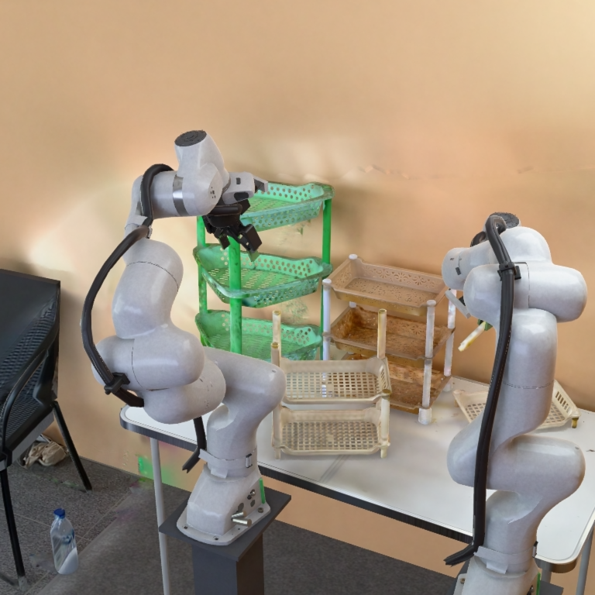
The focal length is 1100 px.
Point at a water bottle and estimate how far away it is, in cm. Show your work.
Location: (65, 558)
Edges: (52, 547), (75, 544)
Apparent size = sqrt((75 - 52)^2 + (547 - 544)^2) = 23 px
Actual size: about 7.1 cm
Depth = focal length * actual size / apparent size = 1100 * 7.1 / 23 = 339.6 cm
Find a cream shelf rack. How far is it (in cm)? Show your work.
Location: (377, 410)
Edges: (272, 428), (388, 427)
Apparent size = sqrt((388 - 272)^2 + (428 - 427)^2) = 116 px
Actual size: about 27.9 cm
Depth = focal length * actual size / apparent size = 1100 * 27.9 / 116 = 264.6 cm
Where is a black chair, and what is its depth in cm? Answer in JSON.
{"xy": [31, 393], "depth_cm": 353.8}
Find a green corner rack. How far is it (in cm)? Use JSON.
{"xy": [245, 296], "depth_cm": 278.8}
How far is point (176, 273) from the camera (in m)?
2.087
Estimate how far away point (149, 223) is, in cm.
220.7
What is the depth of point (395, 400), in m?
2.893
